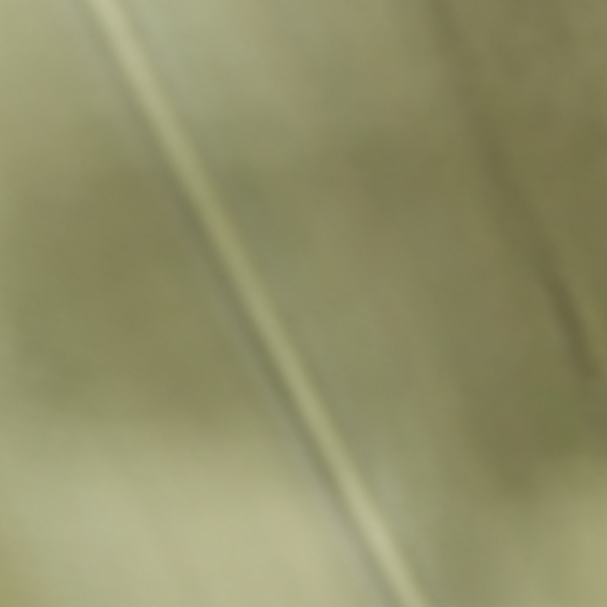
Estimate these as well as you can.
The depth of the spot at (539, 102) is 20.0 centimetres.
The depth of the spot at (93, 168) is 22.0 centimetres.
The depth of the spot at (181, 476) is 23.4 centimetres.
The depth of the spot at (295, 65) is 20.6 centimetres.
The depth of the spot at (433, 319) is 21.5 centimetres.
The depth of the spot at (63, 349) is 23.2 centimetres.
